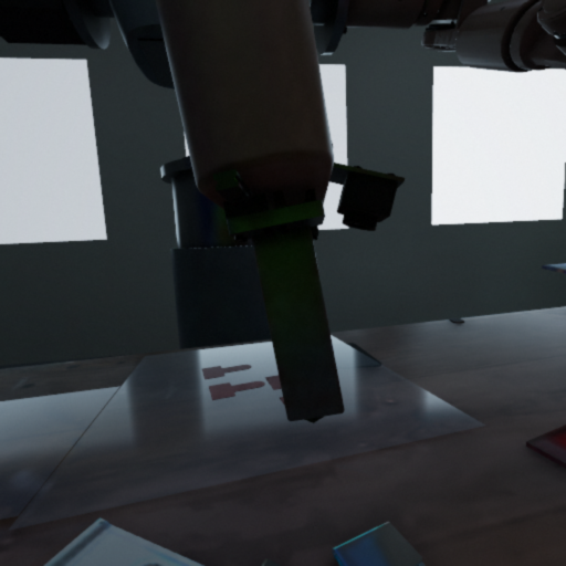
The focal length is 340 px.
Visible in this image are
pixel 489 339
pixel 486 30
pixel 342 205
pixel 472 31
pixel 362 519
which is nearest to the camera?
pixel 362 519

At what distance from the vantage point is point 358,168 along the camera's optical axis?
0.516ft

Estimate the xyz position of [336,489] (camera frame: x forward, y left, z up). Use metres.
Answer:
(0.138, -0.022, -0.083)

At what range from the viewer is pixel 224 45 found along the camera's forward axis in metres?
0.099

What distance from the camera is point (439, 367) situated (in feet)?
0.840

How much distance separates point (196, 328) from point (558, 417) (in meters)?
0.400

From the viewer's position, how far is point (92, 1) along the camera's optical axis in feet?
1.511

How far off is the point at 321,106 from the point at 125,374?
250mm

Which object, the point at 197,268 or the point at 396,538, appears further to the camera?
the point at 197,268

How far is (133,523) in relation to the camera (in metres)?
0.126

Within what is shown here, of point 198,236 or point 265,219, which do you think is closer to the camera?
point 265,219

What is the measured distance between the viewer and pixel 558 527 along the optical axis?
11.6cm

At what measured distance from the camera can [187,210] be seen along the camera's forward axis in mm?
470

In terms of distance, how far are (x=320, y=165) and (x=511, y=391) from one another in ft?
0.643

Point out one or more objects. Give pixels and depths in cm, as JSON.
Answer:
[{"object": "clear plastic sheet", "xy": [157, 429], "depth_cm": 18.4}]

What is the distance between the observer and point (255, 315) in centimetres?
47.7

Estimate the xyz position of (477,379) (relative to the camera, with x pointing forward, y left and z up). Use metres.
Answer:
(0.232, -0.132, -0.066)
